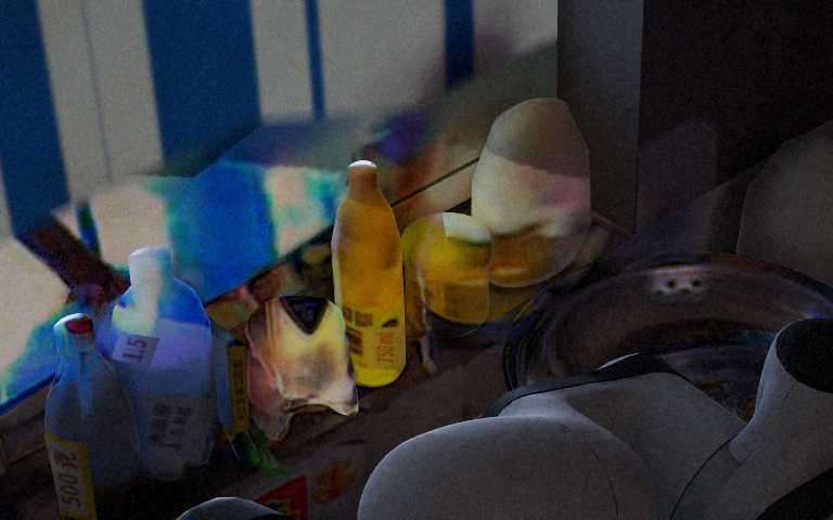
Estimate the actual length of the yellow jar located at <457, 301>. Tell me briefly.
Looks like 0.13 m.

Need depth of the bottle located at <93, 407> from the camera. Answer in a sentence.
Its depth is about 1.72 m.

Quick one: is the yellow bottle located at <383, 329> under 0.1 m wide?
Yes

